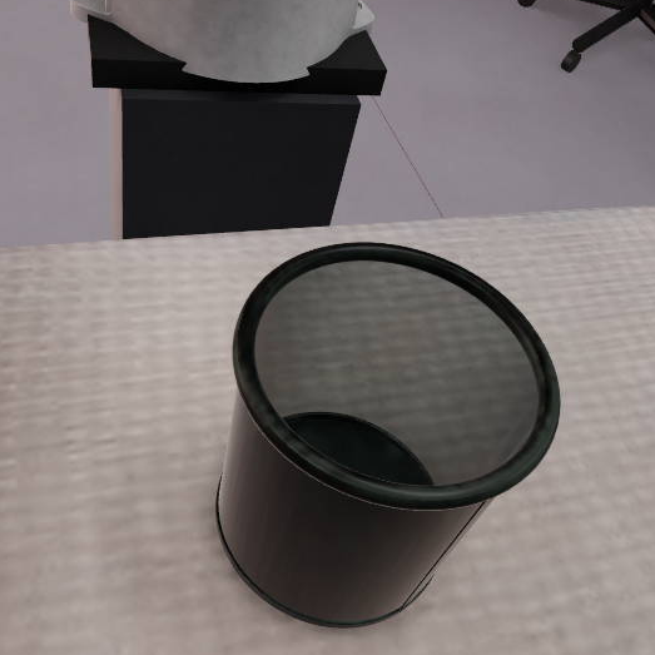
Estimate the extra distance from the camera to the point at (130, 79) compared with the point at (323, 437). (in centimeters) 12.6 cm
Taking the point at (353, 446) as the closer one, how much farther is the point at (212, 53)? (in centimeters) 12.3 cm
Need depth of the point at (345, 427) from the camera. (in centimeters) 29.9 cm
